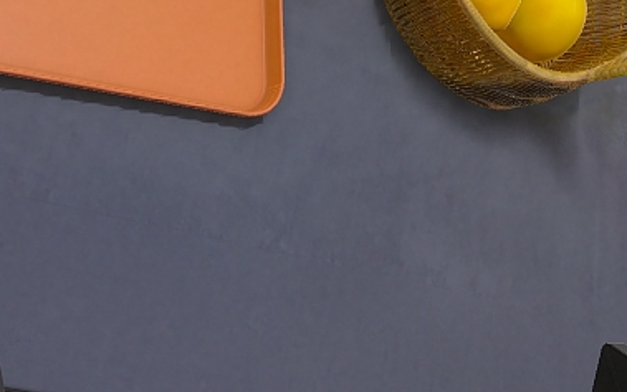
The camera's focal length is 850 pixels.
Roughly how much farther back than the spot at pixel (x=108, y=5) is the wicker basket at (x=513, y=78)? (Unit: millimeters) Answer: It's 124 mm deeper.
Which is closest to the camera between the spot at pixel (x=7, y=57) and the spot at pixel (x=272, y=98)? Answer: That's the spot at pixel (x=7, y=57).
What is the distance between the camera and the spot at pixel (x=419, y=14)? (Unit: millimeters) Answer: 608 mm from the camera.
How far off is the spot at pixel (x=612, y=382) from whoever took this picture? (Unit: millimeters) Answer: Roughly 125 mm from the viewpoint.
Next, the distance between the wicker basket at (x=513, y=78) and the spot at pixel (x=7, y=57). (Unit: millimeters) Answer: 350 mm or so.
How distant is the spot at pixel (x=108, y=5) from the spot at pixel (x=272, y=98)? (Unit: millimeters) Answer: Around 118 mm.
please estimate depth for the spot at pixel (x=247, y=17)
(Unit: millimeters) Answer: I'd say 554 mm.
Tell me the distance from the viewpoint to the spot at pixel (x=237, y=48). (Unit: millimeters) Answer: 544 mm or so.
